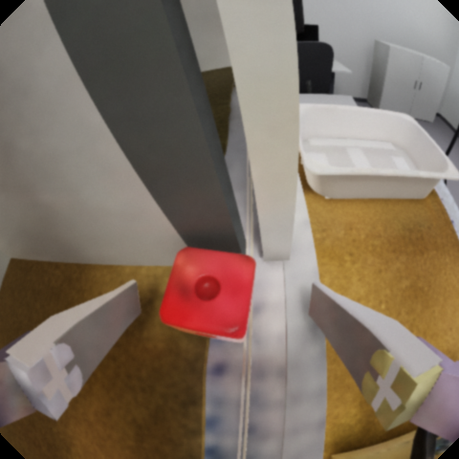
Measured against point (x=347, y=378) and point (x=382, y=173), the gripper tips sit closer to point (x=347, y=378).
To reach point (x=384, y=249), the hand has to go right.
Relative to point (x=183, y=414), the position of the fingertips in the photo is higher.
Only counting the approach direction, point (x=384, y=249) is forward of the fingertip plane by 25 cm.
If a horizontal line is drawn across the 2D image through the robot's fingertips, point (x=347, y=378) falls below it.
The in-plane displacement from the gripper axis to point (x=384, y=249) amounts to 30 cm to the right and 3 cm down.
